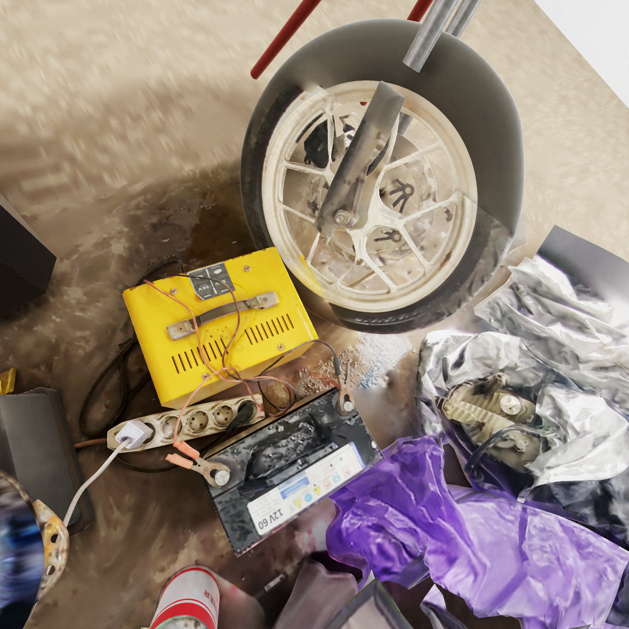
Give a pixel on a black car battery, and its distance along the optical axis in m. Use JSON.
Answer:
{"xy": [290, 478], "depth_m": 0.501}

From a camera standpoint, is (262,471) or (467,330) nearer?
(262,471)

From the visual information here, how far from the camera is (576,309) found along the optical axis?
0.790m

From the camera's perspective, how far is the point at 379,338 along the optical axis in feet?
2.913

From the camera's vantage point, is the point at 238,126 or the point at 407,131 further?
the point at 407,131

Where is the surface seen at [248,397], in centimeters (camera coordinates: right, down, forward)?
(-15.3, 19.1, 71.6)

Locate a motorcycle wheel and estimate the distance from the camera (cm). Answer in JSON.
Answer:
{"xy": [480, 150], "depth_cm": 49.2}

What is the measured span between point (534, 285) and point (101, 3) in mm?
1633

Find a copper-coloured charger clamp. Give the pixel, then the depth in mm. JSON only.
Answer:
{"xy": [342, 388], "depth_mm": 548}

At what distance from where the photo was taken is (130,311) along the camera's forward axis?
54.2cm

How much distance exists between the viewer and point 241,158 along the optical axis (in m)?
0.694

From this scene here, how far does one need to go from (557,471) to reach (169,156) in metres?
1.245

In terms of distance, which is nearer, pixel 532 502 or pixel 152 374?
pixel 152 374

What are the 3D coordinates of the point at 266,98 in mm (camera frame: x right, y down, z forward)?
(-92, -416, 596)

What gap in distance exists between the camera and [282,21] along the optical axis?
4.026 ft

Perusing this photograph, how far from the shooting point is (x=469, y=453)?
28.49 inches

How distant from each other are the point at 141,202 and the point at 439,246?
0.922 m

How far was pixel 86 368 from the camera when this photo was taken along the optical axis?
68.6 cm

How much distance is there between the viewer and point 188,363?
1.752 feet

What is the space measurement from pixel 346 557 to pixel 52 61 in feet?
4.820
